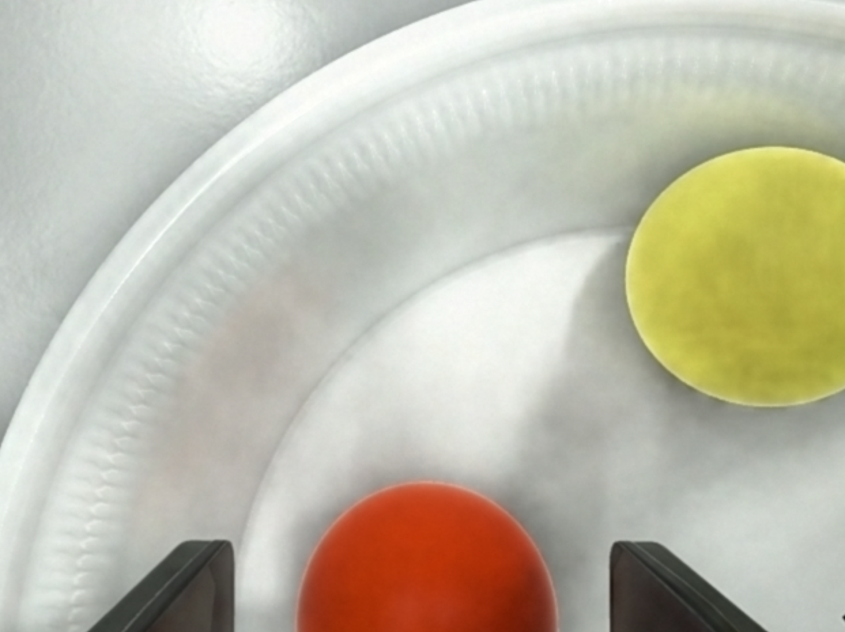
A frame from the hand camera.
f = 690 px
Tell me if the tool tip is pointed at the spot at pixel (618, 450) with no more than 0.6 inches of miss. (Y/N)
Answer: N
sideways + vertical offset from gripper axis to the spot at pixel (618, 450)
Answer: right 1.5 inches / up 0.6 inches
